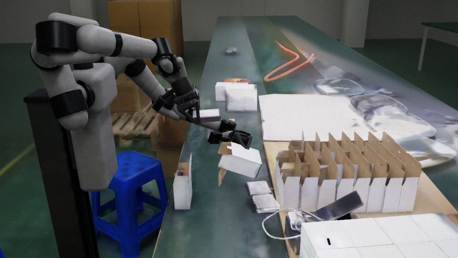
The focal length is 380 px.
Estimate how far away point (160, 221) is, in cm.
244.5
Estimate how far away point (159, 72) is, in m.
1.126
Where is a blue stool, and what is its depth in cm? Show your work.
Position in the image: (133, 178)
Edge pixels: (107, 234), (159, 160)
Apparent span = sqrt((159 - 107)**2 + (234 - 160)**2) = 90 px
True span ~ 55.0 cm
Depth = focal length * true span / apparent span = 380 * 55.0 / 90 = 232.2 cm
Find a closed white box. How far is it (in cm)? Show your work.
Position in the image: (238, 92)
Edge pixels: (225, 97), (257, 97)
Apparent span = 257 - 225 = 32 px
True span ~ 19.3 cm
Depth = focal length * true span / apparent span = 380 * 19.3 / 32 = 229.2 cm
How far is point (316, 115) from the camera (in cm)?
223.6
